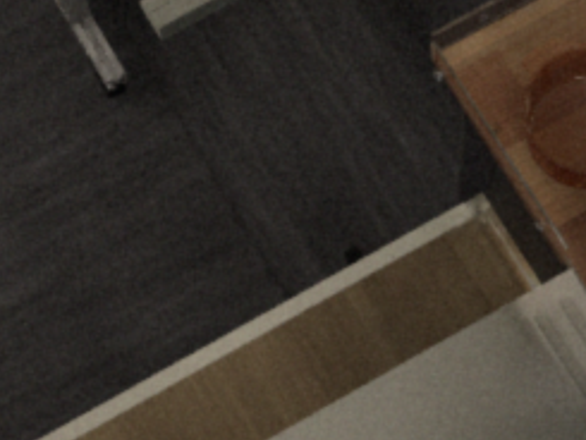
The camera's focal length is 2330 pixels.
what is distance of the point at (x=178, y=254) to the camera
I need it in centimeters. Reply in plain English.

About 209 cm.

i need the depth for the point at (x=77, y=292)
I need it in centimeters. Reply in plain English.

Looks like 209 cm.

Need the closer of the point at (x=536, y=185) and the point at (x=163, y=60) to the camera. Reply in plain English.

Should be the point at (x=536, y=185).

